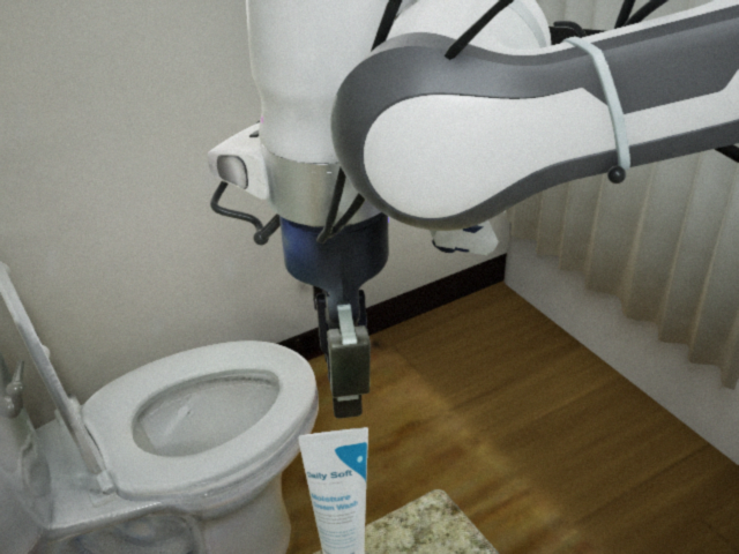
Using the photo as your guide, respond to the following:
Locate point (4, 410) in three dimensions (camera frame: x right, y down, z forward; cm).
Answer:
(-54.8, 20.0, 126.0)

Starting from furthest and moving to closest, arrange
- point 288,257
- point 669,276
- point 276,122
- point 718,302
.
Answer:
point 669,276 > point 718,302 > point 288,257 > point 276,122

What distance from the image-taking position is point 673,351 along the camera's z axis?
85.19 inches

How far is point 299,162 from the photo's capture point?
0.512 m

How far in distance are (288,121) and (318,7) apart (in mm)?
74

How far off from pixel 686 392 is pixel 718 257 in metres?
0.465

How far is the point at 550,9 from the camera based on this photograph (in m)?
2.088

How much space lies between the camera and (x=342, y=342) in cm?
56.3

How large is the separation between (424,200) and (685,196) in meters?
1.697

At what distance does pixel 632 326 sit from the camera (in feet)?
7.441

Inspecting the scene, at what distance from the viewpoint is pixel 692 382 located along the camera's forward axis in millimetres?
2143

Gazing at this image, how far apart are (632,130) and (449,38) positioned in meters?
0.094

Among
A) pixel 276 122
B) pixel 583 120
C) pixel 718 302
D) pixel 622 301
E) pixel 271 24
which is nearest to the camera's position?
pixel 583 120

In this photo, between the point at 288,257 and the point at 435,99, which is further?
the point at 288,257

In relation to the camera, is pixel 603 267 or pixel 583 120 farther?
pixel 603 267

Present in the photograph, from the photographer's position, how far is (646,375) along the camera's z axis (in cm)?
228.5

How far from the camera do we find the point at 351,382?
0.588m

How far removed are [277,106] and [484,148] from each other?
16.3cm

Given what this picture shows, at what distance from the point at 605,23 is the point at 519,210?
641 mm

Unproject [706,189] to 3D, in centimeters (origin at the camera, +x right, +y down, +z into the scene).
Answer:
(73.9, -19.1, 184.5)

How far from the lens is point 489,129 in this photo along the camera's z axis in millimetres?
382

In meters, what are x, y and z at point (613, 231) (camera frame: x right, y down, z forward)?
(0.625, -0.117, 2.150)

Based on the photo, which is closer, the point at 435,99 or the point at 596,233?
the point at 435,99
